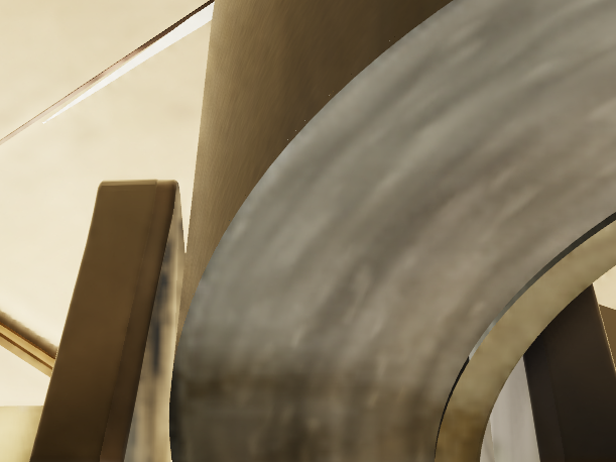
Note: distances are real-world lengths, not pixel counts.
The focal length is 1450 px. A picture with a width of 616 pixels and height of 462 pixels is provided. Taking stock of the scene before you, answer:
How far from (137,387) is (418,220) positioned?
0.086 feet

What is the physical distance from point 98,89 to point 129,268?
0.106 m

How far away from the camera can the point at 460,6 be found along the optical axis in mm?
89

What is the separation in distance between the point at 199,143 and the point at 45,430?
33mm

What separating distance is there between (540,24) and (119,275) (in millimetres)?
47

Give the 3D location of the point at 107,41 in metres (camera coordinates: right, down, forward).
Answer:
(-0.030, -0.028, 0.218)

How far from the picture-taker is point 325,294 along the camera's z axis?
0.108 meters

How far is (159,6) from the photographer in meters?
0.214

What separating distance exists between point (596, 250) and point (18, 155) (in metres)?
0.148

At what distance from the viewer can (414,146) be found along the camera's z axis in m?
0.097

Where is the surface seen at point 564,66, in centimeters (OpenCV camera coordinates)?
(1.6, -1.1, 9.2)

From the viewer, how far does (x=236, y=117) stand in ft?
0.366

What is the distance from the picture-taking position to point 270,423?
11.9 centimetres

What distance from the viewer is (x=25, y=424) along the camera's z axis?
0.379 ft

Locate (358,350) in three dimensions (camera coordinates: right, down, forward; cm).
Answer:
(0.4, 0.9, 11.2)

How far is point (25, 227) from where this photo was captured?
24.5 centimetres

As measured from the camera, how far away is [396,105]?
0.311 ft
